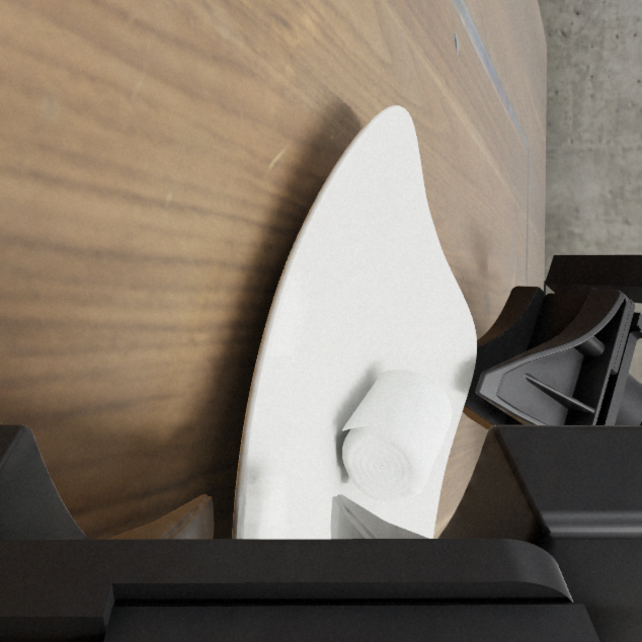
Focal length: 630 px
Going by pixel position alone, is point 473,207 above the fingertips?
Yes.
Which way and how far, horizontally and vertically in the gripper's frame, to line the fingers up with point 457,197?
Go 126 mm to the right and 50 mm down.
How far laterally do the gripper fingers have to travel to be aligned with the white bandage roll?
Approximately 34 mm to the right.
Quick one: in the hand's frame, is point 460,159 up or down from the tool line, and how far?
The gripper should go 29 mm down.
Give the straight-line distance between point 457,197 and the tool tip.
The fingertips are 333 mm from point 457,197.
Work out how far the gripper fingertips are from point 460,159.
Close to 352 mm.
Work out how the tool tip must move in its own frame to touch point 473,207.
Using the gripper's own axes, the move from the fingertips to point 473,207 is 152 mm to the right, 78 mm down and 348 mm forward.
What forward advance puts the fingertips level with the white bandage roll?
61 mm in the pointing direction.
